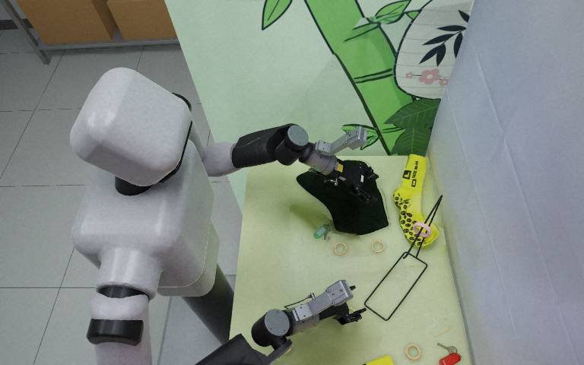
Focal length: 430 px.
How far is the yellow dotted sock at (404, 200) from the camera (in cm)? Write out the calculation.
Actual span ≈ 8.0 cm
Edge pixels: (393, 200), (421, 200)
Span in pixels = 421 - 393 = 28 px
Depth = focal length · actual span / span in pixels = 430 · 8.0 / 28 = 122.9 cm
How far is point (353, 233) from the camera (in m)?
1.26
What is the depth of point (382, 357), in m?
1.06
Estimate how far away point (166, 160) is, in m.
0.64
